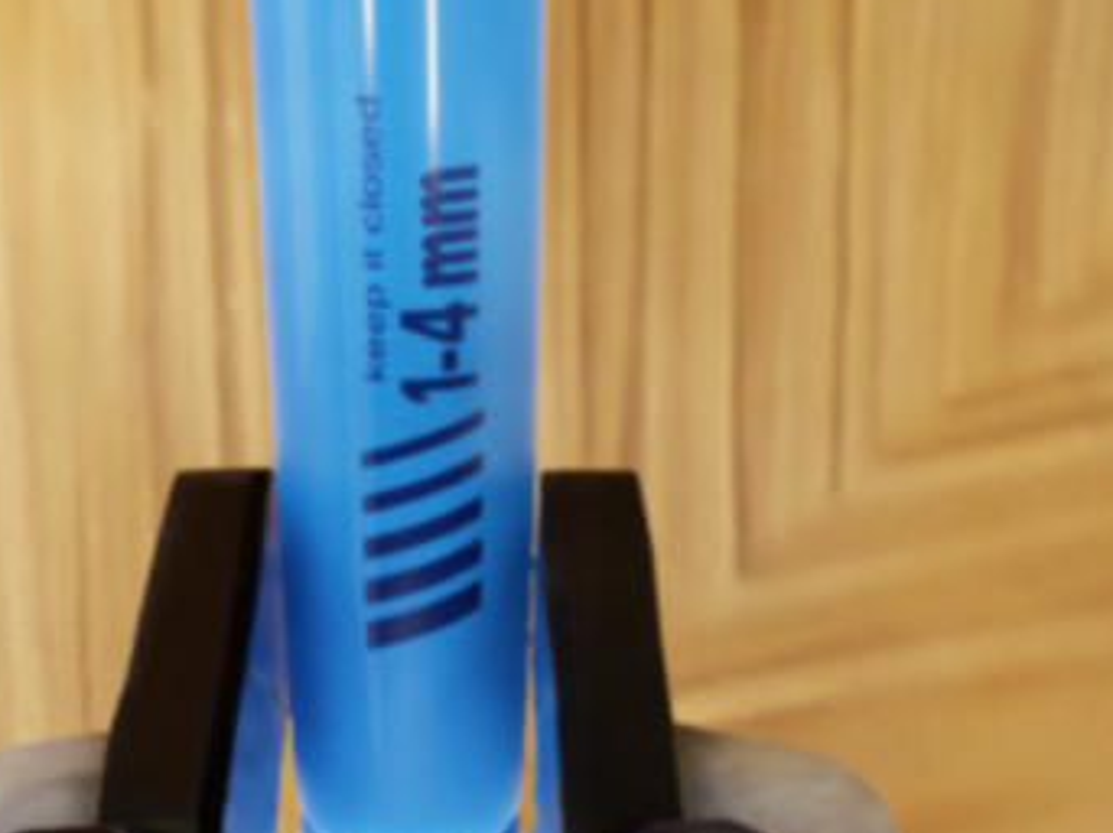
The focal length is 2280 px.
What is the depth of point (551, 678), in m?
0.13
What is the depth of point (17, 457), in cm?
24.6
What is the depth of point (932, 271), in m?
0.24
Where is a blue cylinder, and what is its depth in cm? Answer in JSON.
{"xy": [395, 92], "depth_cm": 13.3}
